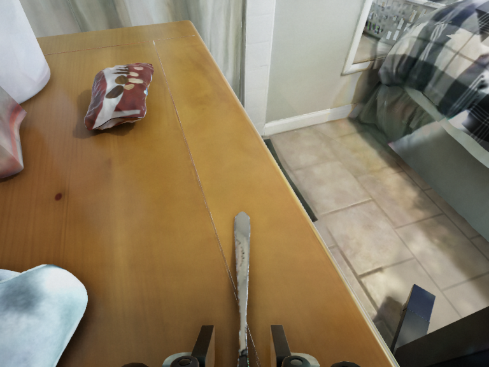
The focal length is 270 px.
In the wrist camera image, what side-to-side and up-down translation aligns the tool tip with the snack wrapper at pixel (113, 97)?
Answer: 14.4 centimeters to the left and 20.1 centimeters up.
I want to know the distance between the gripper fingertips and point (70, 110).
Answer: About 33.5 centimeters from point (70, 110).
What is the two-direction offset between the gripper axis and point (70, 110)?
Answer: Aligning the claw with point (70, 110) in the tool frame takes 21.5 centimeters to the left and 20.0 centimeters up.
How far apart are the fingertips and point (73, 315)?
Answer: Close to 10.6 centimeters.
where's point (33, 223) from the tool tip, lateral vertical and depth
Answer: Shift 17.9 centimeters to the left, 6.5 centimeters up and 7.0 centimeters forward.
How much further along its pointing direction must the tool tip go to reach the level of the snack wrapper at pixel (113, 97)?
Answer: That'd be 12.4 centimeters.
